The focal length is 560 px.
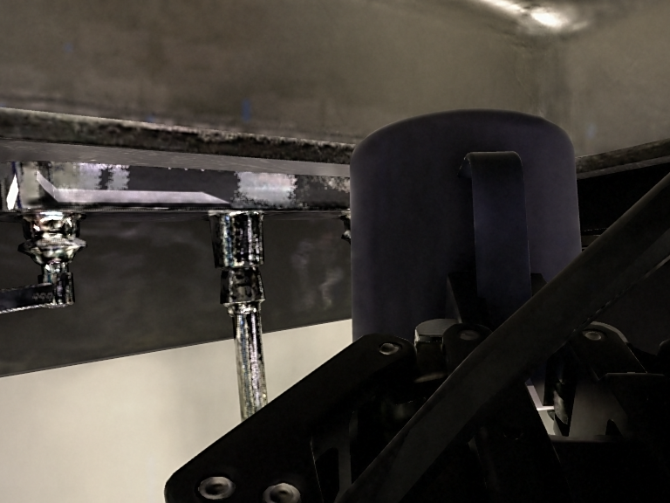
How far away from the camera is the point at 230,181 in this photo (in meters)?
0.32

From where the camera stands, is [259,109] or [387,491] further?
[259,109]

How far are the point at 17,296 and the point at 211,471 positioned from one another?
0.22 metres

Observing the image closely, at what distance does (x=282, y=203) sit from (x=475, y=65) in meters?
0.19

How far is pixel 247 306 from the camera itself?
1.103 ft

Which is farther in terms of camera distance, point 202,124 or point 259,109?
point 259,109

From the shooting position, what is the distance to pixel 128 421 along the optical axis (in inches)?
14.63

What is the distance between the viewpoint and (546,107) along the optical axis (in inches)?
17.85

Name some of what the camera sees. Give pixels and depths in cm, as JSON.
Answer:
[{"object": "faucet spout", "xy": [250, 364], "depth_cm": 33.5}]

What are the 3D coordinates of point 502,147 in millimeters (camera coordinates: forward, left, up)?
(182, -56, 35)

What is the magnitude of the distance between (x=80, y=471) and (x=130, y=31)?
0.851ft

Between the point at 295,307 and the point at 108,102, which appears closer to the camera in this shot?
the point at 108,102

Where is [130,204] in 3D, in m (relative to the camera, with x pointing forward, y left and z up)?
(0.283, 0.101, 0.023)

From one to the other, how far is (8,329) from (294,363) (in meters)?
0.20

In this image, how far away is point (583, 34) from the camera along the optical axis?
444 millimetres

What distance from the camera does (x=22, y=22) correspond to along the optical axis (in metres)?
0.23

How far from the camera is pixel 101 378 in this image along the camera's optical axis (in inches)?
14.33

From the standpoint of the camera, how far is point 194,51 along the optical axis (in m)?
0.28
